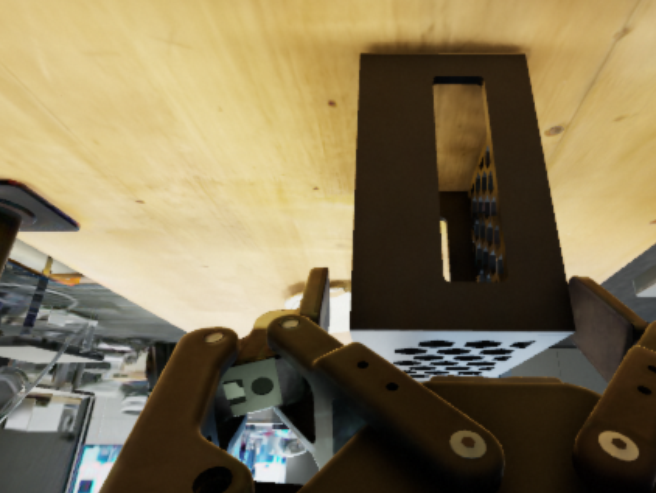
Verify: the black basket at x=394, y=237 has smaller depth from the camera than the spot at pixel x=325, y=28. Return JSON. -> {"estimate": true}
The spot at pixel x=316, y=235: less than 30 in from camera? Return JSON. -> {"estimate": true}
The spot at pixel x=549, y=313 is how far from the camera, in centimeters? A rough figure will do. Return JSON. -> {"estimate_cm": 14}
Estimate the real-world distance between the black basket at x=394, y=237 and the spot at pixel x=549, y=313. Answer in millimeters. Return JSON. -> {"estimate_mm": 61}
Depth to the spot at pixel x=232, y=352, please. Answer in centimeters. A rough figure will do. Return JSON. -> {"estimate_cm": 11}
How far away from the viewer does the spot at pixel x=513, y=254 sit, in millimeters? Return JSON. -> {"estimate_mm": 154}
